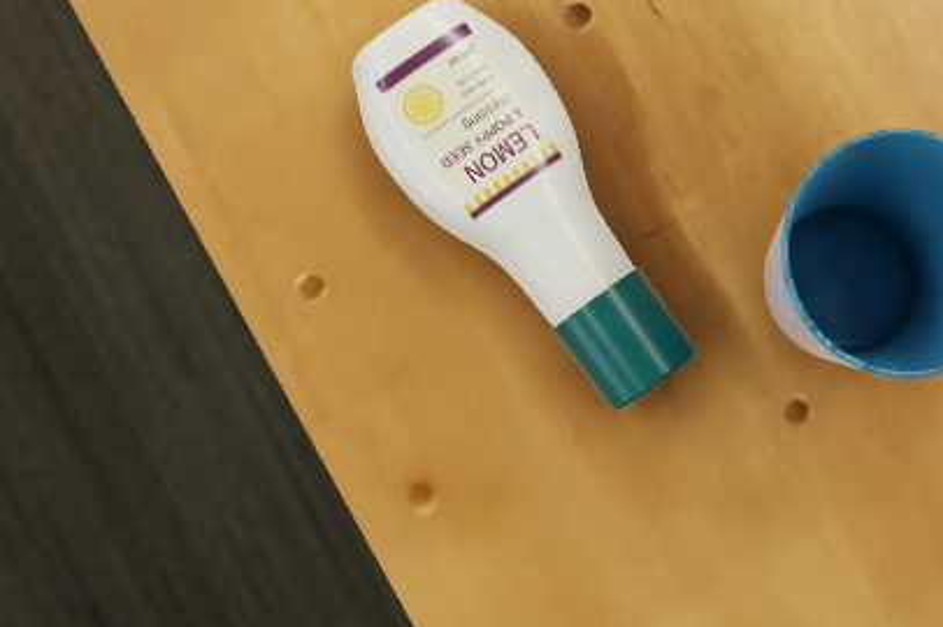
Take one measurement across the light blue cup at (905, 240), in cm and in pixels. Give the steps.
True size: about 7.7 cm
Edges: (862, 371), (941, 134)
Apparent size = sqrt((941 - 862)^2 + (371 - 134)^2) = 250 px
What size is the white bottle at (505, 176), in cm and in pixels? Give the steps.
True size: about 11.0 cm
Edges: (394, 24), (594, 297)
Apparent size = sqrt((594 - 394)^2 + (297 - 24)^2) = 338 px
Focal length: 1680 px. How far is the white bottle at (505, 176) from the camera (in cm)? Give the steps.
Depth = focal length * true size / apparent size = 1680 * 11.0 / 338 = 54.7 cm
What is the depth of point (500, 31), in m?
0.559
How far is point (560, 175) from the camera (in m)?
0.552
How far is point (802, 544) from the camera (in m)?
0.585
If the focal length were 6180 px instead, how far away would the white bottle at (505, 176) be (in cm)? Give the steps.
Depth = focal length * true size / apparent size = 6180 * 11.0 / 338 = 201.1 cm
